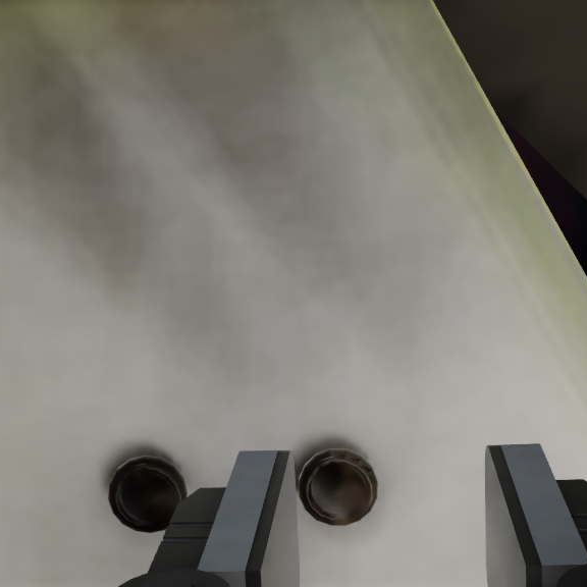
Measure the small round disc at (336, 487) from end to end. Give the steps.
Physical span ≈ 1.4 cm
Endpoints: (298, 487), (378, 487)
Apparent span = 378 − 298 = 80 px
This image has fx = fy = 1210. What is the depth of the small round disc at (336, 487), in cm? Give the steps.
Distance from the camera = focal length × physical span ÷ apparent span = 1210 × 1.4 ÷ 80 = 21.2 cm
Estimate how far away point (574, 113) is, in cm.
33.2
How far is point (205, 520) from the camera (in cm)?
14.5
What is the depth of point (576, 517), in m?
0.142
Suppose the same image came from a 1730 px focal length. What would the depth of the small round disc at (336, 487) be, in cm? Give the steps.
Distance from the camera = focal length × physical span ÷ apparent span = 1730 × 1.4 ÷ 80 = 30.3 cm
